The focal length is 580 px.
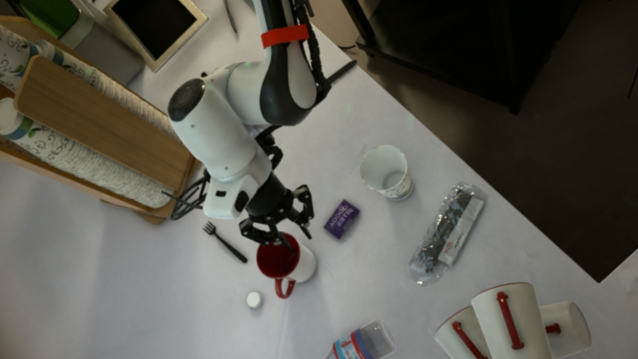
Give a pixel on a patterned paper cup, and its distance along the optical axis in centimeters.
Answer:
(385,166), 110.6 centimeters

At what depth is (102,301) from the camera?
1.288 m

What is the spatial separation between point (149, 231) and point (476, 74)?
1204mm

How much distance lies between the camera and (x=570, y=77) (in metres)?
1.947

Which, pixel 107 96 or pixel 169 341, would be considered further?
pixel 169 341

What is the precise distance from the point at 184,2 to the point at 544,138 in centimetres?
120.6

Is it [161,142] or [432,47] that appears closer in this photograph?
[161,142]

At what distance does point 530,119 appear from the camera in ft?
6.407

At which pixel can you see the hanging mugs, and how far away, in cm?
(526, 325), 70.7 cm

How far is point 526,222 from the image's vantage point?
40.16 inches

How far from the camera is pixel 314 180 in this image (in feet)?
3.916

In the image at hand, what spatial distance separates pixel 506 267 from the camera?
3.312ft

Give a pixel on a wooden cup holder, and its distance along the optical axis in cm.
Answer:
(150, 154), 117.9 cm

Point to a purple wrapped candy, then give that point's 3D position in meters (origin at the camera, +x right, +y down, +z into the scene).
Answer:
(333, 224), at (0.028, 0.087, 1.132)

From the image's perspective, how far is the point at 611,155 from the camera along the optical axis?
1826 millimetres

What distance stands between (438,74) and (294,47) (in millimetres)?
1250

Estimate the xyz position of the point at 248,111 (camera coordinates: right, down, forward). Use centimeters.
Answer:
(-10.3, -10.0, 86.3)

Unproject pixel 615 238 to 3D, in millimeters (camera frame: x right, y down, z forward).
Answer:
(890, 178, 1750)

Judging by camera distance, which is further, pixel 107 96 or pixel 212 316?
pixel 212 316

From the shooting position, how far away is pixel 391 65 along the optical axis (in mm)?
2204

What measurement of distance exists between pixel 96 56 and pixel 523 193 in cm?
133.1
